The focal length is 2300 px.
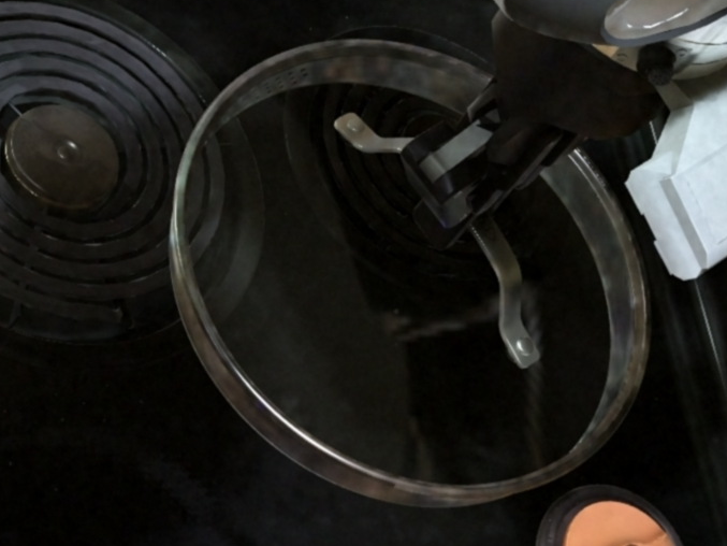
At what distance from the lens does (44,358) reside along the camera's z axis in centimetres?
115.7

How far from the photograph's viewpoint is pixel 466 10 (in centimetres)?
142.4

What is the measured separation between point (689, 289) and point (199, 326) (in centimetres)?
48.4

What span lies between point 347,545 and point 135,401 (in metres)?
0.132

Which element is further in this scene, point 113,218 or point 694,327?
point 694,327

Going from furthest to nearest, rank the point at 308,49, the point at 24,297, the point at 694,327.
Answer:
the point at 694,327, the point at 24,297, the point at 308,49

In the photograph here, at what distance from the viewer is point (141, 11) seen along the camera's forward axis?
1303 mm

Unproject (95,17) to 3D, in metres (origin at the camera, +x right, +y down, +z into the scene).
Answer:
(-0.147, -0.140, 1.267)

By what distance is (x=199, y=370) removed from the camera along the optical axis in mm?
1201

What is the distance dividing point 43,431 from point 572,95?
398 millimetres

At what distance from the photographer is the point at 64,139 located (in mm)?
1216

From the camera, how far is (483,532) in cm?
123.3

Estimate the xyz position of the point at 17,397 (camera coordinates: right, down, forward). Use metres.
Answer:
(-0.171, 0.061, 1.143)

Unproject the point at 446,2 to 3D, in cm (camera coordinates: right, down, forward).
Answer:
(5.1, -16.6, 141.7)

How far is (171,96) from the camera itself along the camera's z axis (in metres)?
1.265

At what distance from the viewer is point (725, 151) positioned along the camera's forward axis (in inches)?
32.21

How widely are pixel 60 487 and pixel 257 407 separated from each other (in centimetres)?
19.9

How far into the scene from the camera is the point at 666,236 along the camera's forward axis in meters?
0.813

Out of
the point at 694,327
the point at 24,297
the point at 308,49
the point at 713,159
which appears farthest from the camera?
the point at 694,327

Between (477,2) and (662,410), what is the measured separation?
0.283 metres

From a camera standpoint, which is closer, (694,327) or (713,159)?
(713,159)

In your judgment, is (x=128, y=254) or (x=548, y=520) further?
(x=128, y=254)
